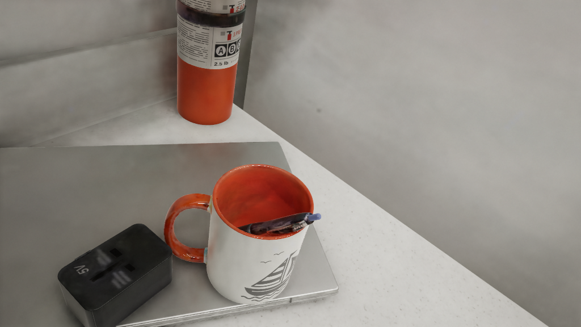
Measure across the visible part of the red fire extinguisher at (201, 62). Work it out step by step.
Actual size ≈ 8.1 cm
Opposite edges: (177, 62), (237, 62)
Size in pixels = 237 - 177 = 60 px
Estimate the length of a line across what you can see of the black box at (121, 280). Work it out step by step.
Actual size ≈ 6.1 cm
Opposite edges: (95, 247), (141, 305)
Size in pixels = √((141 - 95)² + (305 - 247)²) = 74 px
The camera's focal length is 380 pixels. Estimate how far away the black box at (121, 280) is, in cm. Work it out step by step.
Distance = focal length × actual size / size in pixels = 380 × 6.1 / 74 = 31.3 cm
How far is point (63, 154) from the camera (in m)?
0.428
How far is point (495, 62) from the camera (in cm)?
40.4
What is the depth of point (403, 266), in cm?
43.2
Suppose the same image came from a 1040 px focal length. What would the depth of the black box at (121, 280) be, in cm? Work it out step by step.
Distance = focal length × actual size / size in pixels = 1040 × 6.1 / 74 = 85.7 cm
